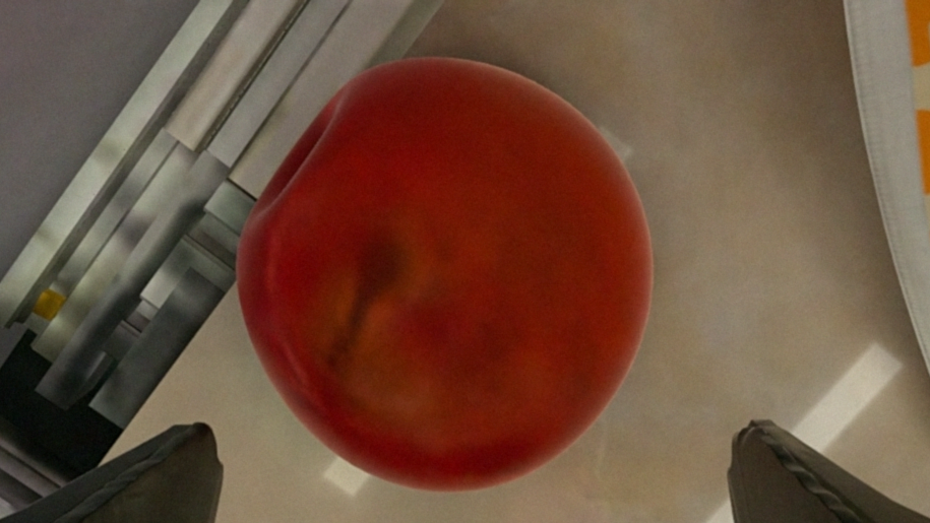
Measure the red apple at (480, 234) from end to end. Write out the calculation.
Physical size: about 7.1 cm
Edges: (325, 446), (574, 107)
Size in pixels = sqrt((574 - 325)^2 + (446 - 107)^2) = 421 px
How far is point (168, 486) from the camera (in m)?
0.130
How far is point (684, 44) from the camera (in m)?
0.198
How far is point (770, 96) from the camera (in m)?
0.201
